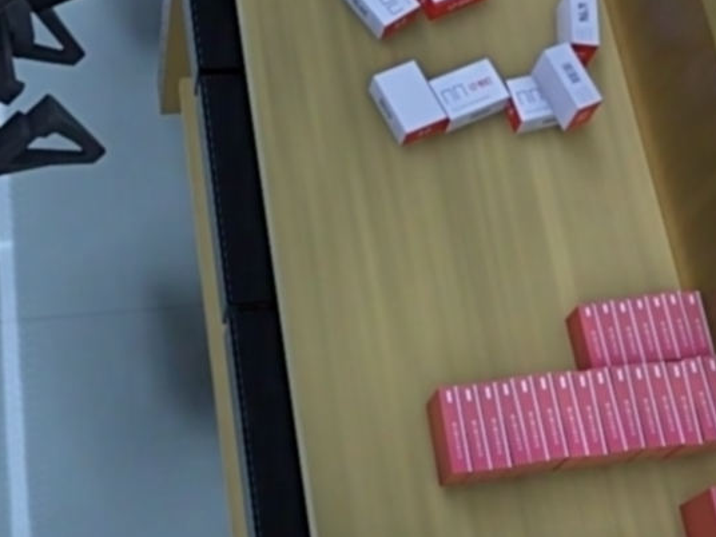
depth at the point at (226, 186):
127.3 cm
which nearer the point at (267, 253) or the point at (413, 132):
The point at (413, 132)
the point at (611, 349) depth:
98.0 cm
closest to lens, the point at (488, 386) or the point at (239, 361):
The point at (488, 386)
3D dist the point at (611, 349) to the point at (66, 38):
43.3 cm
